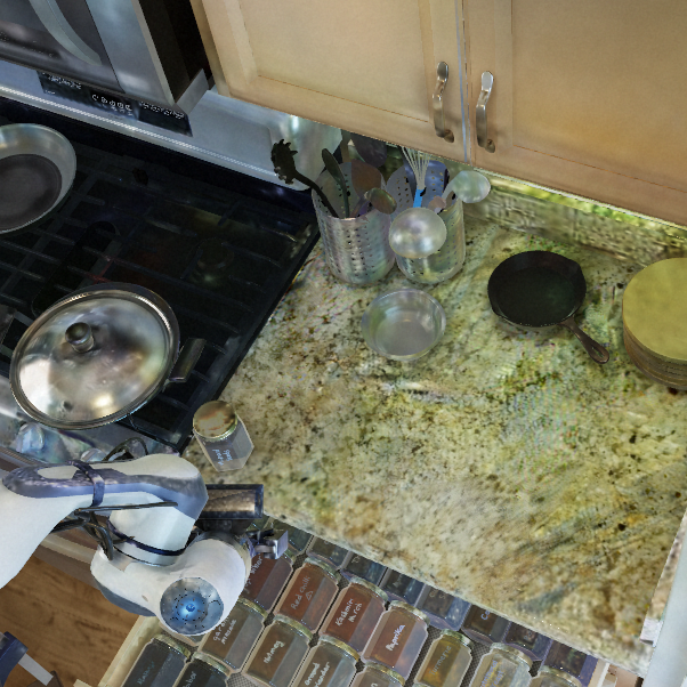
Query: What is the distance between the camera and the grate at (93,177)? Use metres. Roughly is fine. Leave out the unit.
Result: 2.1
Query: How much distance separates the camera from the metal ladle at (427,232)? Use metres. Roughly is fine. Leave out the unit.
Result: 1.7
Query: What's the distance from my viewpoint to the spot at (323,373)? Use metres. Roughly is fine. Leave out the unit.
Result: 1.8
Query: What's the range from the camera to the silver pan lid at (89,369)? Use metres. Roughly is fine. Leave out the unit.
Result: 1.7
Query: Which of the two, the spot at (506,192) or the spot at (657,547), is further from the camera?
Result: spot at (506,192)
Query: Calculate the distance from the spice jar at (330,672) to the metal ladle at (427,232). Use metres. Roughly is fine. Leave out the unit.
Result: 0.7
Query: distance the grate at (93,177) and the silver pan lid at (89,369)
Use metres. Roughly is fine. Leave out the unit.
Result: 0.5
